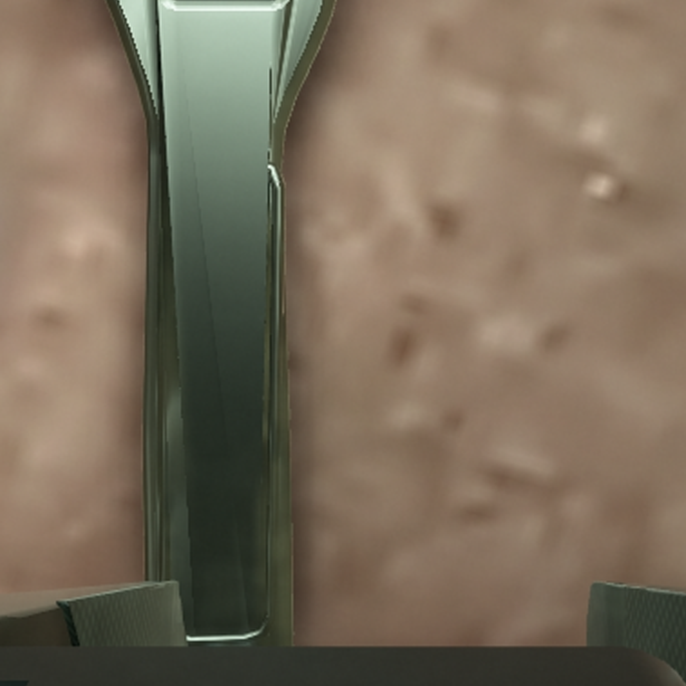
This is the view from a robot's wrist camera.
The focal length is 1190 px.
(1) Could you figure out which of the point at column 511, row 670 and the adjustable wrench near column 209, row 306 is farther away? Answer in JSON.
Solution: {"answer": "adjustable wrench near column 209, row 306"}
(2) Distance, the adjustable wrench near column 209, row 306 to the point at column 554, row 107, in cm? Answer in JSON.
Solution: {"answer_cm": 6.0}
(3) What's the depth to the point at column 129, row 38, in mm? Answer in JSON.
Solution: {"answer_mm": 163}
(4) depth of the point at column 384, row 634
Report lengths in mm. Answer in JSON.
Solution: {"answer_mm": 197}
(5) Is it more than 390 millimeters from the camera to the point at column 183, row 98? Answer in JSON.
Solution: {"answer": false}
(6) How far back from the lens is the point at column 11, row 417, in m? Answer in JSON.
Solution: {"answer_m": 0.184}
